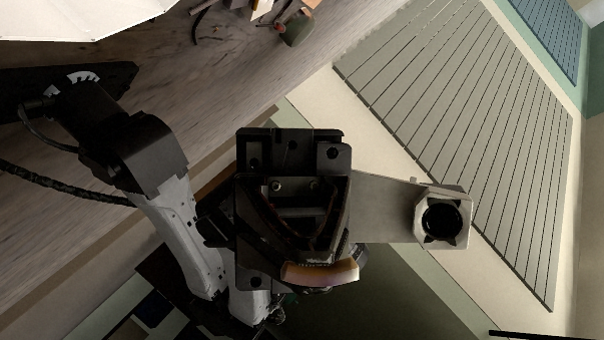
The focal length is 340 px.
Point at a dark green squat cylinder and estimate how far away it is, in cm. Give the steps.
Pixel: (295, 26)
Endpoints: (284, 42), (312, 14)
Apparent span = √((312 - 284)² + (42 - 14)²) = 40 px
Real span ≈ 9.9 cm
Distance from the camera = focal length × real span / apparent span = 340 × 9.9 / 40 = 84.2 cm
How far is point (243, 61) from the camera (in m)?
0.85
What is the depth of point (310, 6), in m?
0.90
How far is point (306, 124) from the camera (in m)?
1.93
